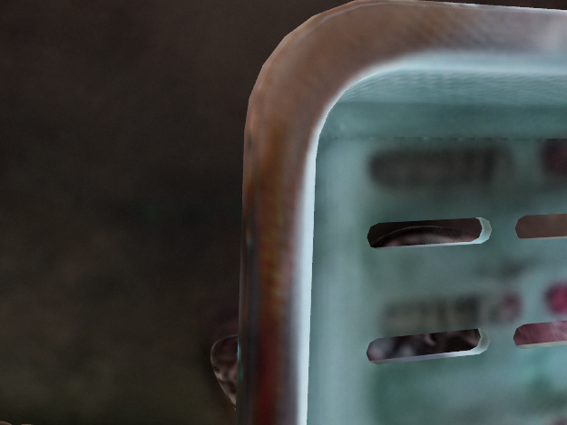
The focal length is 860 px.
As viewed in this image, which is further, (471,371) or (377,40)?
(471,371)

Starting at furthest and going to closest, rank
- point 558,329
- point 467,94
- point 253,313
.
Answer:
1. point 558,329
2. point 467,94
3. point 253,313

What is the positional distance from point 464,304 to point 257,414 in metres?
0.045

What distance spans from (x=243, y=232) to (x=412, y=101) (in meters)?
0.035

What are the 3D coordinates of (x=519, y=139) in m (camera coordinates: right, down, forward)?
(0.035, -0.011, 0.128)

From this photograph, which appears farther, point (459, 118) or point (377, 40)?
point (459, 118)

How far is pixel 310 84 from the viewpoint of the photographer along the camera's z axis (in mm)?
92

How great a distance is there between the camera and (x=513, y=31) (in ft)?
0.328

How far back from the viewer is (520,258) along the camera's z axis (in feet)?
0.424

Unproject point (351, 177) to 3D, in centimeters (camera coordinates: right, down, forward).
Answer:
(0.9, -0.5, 11.9)

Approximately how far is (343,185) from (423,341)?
24.6 centimetres

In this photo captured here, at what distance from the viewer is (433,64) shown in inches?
3.86

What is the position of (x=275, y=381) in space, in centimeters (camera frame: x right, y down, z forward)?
(-0.1, 1.8, 9.4)

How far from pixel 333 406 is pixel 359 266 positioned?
0.020 meters

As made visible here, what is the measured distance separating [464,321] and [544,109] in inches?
1.29

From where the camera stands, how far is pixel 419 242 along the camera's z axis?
13.66 inches

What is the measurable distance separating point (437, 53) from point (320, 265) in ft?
0.116

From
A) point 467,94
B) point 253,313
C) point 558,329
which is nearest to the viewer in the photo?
point 253,313

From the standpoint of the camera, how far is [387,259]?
0.401 ft

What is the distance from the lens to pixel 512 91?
11.3 centimetres

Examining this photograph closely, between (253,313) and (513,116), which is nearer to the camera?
(253,313)

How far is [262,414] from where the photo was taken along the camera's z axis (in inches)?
3.68

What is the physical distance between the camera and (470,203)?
126 mm
